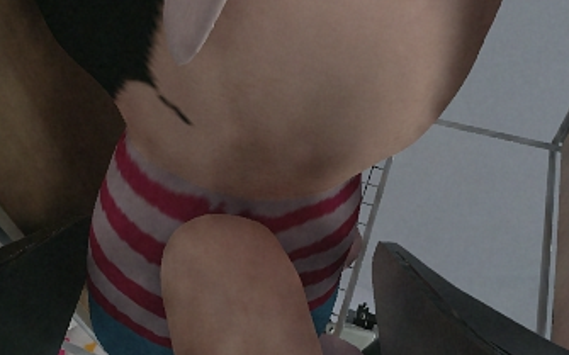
(1) How much distance separates the camera from the spot at pixel 544,309? [m] No need to be exact. Just the number.
Solution: 0.24
(2) How far does the spot at pixel 394,350 lie from the point of view of this shot? [m] No need to be exact. Just the number.
Solution: 0.13
(3) Farther one, the spot at pixel 148,50 or the spot at pixel 338,199?
Solution: spot at pixel 338,199
(4) Out of the spot at pixel 126,185 and the spot at pixel 396,77, which is closer in?
Solution: spot at pixel 396,77
(5) Find the depth of the spot at pixel 262,287. [m] No need to be exact. Just the number.
Solution: 0.09
(6) How far would I have to move to get from the spot at pixel 396,77 to the spot at pixel 126,185 in a straight line? [m] No need to be exact. Just the number.
Solution: 0.07
(7) What is the true 3D distance from the spot at pixel 262,287 to the spot at pixel 148,50? [m] No need to be exact. Just the number.
Solution: 0.05
